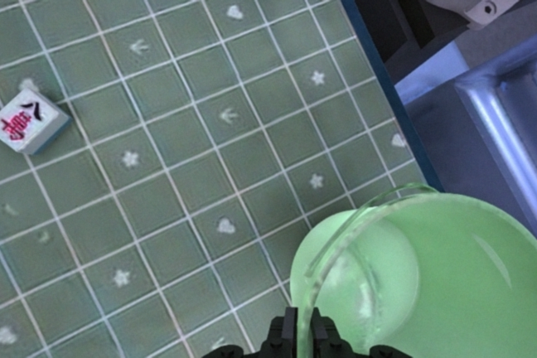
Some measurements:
1. What movement along the gripper's own three axes takes its tips to the white mahjong tile? I need it in centimetres. Round it. Say it as you would aloud.
Twenty-one centimetres to the left, then fourteen centimetres up, then seven centimetres forward
